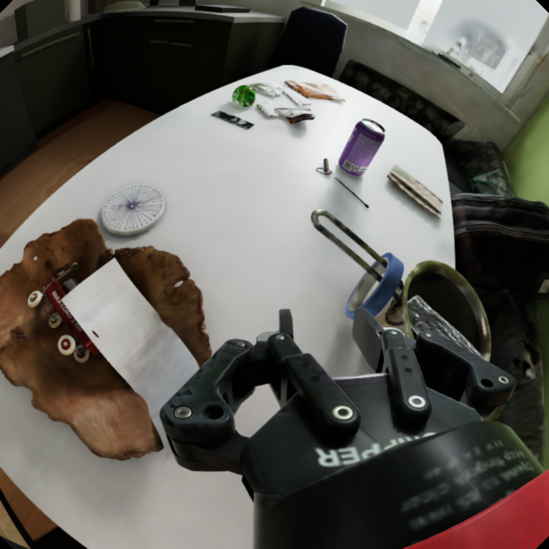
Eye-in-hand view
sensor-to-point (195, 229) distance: 36.8 centimetres
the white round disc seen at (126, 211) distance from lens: 34.8 centimetres
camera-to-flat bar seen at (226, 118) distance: 54.0 centimetres
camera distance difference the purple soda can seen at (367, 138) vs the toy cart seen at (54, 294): 22.5 centimetres
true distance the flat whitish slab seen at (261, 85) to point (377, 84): 105.2 centimetres
